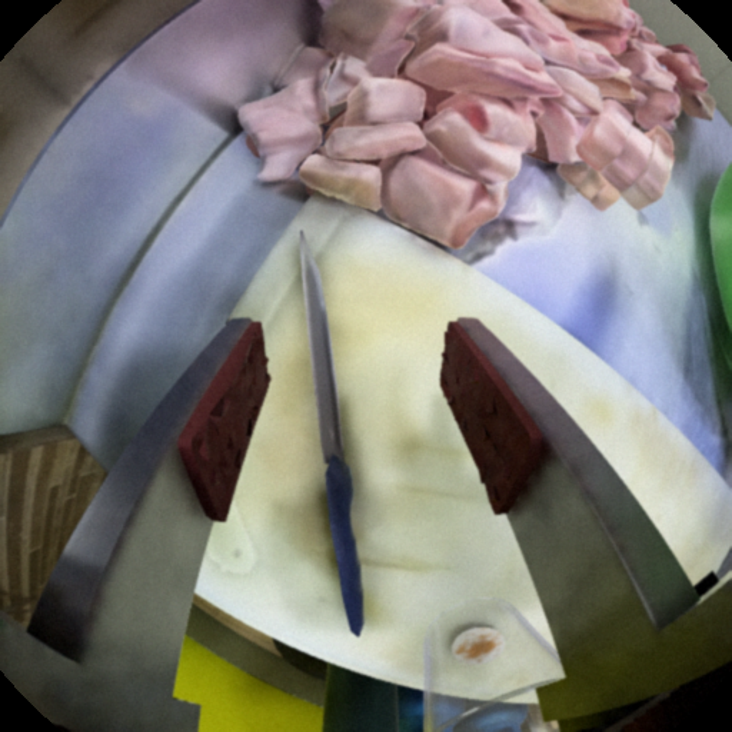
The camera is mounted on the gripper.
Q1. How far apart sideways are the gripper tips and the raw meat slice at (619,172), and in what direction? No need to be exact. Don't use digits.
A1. Right six inches

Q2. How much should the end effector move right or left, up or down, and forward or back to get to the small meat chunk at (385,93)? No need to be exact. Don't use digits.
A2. Right one inch; up three inches; forward four inches

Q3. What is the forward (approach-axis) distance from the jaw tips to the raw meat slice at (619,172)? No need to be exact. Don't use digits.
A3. Three inches

